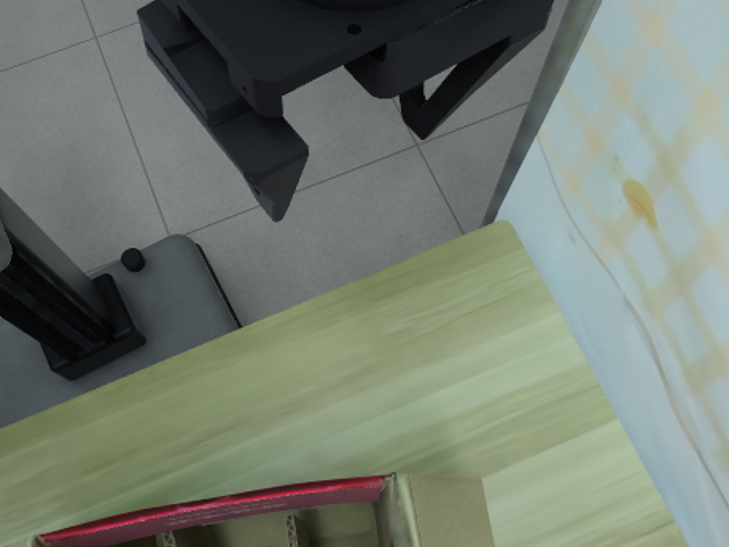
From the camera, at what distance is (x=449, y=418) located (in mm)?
695

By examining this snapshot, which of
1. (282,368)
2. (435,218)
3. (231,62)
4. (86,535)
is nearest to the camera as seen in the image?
(231,62)

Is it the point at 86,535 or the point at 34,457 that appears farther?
the point at 34,457

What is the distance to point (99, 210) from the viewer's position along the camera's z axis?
159.3 cm

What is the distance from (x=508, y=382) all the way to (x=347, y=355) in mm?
161

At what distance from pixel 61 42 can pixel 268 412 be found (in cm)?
144.5

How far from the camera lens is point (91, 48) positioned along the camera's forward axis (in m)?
1.76

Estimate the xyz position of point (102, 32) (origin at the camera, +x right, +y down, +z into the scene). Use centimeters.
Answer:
(-65.4, -60.0, 177.4)

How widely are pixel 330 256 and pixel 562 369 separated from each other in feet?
2.94

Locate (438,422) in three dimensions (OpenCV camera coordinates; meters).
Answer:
(0.072, 0.146, 0.693)

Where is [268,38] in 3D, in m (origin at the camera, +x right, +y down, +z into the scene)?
(-0.025, -0.061, 0.188)

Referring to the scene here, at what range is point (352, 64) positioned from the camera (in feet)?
0.71

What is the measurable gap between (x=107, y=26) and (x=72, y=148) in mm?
352

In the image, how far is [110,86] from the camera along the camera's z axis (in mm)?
1715

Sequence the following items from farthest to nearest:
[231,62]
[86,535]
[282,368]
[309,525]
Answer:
[282,368] → [309,525] → [86,535] → [231,62]

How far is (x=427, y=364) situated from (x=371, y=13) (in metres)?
0.55

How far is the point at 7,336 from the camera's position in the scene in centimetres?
127.9

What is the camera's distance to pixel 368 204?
63.24 inches

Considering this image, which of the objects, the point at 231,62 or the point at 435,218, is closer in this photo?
the point at 231,62

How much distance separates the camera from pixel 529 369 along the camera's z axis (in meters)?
0.71

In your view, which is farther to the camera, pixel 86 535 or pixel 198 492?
pixel 198 492

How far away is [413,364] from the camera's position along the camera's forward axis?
2.343ft

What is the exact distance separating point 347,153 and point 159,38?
1455 mm
